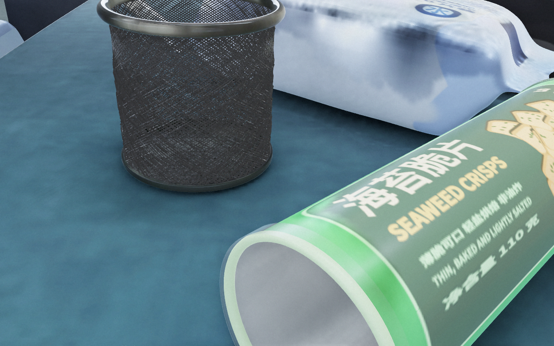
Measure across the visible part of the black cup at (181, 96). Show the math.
Physical size ~ 7.8 cm
Edges: (116, 96), (272, 96)
Size in the image = 272 - 116 = 156 px
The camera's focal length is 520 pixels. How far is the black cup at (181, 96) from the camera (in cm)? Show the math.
Depth = focal length * physical size / size in the image = 520 * 7.8 / 156 = 26.0 cm
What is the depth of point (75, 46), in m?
0.469
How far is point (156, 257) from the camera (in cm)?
21.9
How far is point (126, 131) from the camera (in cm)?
26.6
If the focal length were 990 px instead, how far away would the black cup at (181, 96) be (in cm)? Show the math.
Depth = focal length * physical size / size in the image = 990 * 7.8 / 156 = 49.5 cm
